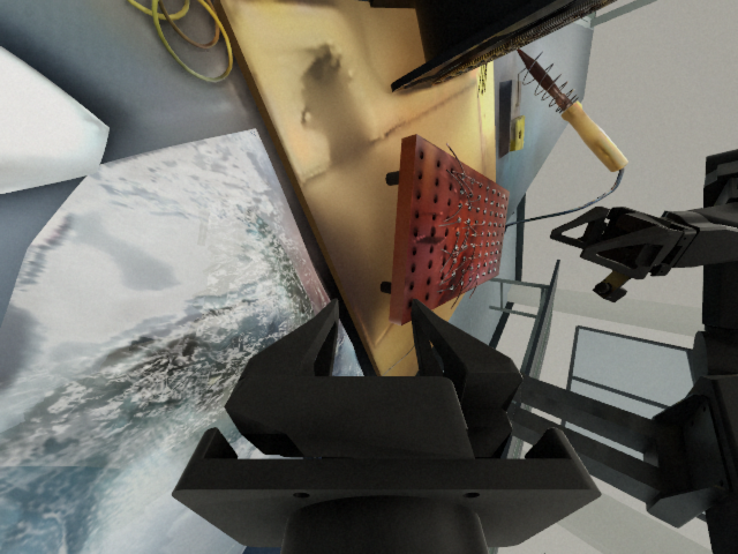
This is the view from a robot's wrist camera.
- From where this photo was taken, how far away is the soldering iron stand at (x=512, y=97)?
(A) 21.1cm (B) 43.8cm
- B
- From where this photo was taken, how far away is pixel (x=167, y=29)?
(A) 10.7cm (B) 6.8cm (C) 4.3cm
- A
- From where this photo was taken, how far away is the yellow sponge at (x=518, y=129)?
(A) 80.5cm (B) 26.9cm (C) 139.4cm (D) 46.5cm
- D
